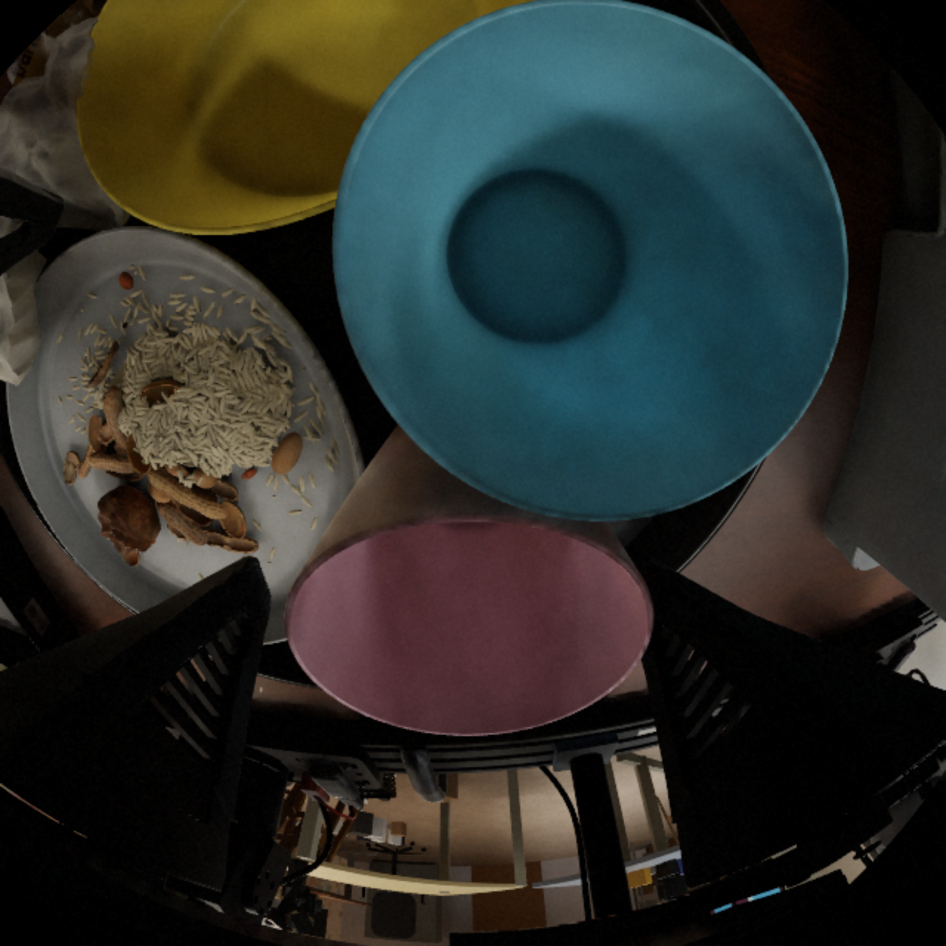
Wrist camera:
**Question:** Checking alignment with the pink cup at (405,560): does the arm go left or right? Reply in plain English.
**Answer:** Easy: left.

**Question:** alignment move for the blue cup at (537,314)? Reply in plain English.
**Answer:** 2.7 cm right and 5.3 cm up, then it's aligned.

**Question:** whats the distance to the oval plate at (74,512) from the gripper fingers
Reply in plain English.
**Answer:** That's about 20.8 cm.

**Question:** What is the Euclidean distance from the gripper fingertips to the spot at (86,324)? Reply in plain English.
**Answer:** Distance is 17.3 cm.

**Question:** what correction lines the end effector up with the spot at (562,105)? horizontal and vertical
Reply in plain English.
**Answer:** The move is 2.3 cm right and 10.3 cm up.

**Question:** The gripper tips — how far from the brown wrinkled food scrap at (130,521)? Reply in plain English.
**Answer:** The fingertips are 14.3 cm from the brown wrinkled food scrap at (130,521).

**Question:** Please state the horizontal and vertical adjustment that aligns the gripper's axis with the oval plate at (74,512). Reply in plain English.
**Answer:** The in-plane displacement from the gripper axis to the oval plate at (74,512) amounts to 19.9 cm left and 2.1 cm down.

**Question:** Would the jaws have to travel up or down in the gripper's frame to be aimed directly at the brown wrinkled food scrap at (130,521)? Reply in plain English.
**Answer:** In the gripper's own frame, pointing straight at the brown wrinkled food scrap at (130,521) requires the gripper to move down.

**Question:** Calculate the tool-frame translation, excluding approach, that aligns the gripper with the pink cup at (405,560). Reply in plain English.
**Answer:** The in-plane displacement from the gripper axis to the pink cup at (405,560) amounts to 1.6 cm left and 2.3 cm down.

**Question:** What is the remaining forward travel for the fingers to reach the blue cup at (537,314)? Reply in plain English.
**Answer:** Approximately 5.9 cm.

